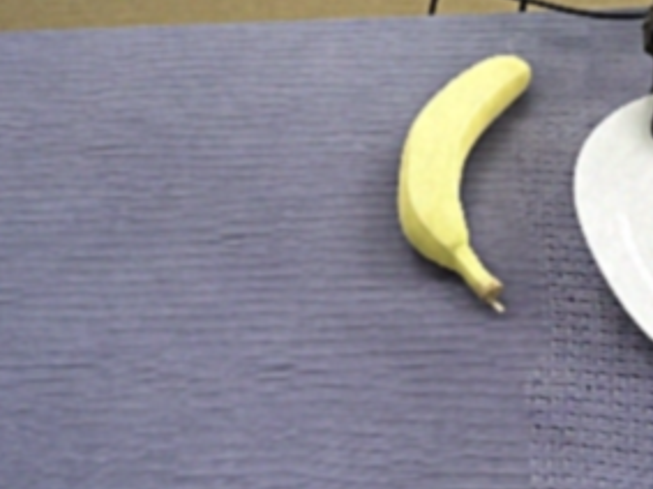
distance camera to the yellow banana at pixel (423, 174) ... 38.5in
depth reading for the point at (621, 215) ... 36.7in
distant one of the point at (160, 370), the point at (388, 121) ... The point at (388, 121)
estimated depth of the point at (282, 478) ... 33.9in
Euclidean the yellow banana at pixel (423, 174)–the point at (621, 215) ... 5.1in
